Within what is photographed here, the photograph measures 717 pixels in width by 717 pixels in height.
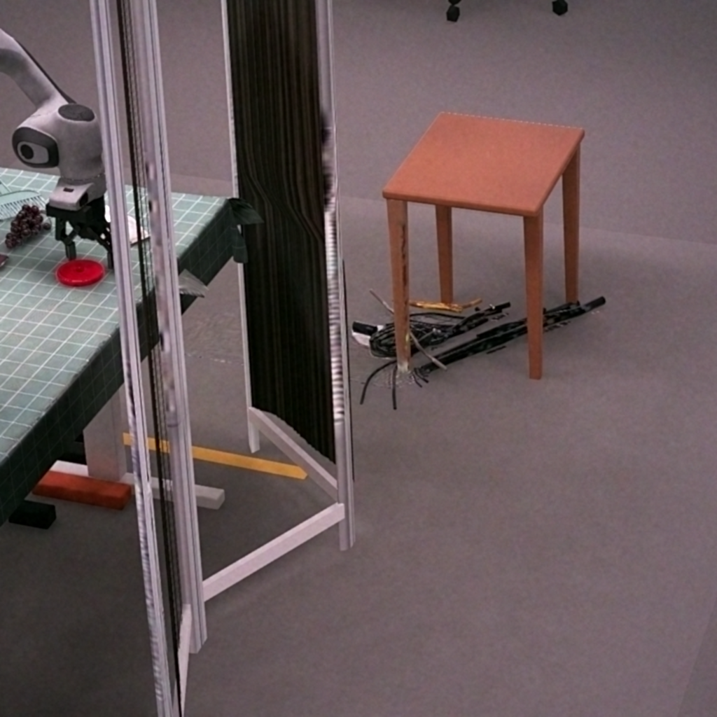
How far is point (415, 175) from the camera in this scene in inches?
206.02

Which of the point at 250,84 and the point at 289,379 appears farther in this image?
the point at 289,379

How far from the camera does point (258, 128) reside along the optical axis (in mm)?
4555

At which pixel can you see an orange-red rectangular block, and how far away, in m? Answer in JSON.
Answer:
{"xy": [50, 480], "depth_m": 4.953}

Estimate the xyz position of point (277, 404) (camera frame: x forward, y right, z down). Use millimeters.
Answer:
(4984, -185, 105)

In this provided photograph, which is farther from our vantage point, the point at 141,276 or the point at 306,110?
the point at 306,110

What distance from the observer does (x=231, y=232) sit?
468.2 centimetres

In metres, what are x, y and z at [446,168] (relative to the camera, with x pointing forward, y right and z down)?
(5.261, 0.212, -0.458)

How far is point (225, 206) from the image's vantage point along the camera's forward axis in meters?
4.632

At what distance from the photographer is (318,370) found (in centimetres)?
474.3

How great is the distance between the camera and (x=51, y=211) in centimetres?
426.8

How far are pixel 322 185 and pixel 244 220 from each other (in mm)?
394

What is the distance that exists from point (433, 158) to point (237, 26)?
946 mm

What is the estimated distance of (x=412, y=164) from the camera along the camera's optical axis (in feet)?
17.333

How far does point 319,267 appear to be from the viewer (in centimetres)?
459.3

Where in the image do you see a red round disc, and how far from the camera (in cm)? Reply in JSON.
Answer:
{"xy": [80, 270], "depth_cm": 436.0}

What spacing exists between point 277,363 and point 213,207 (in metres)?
0.472

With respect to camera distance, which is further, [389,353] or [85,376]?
[389,353]

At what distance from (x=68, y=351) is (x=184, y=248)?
17.65 inches
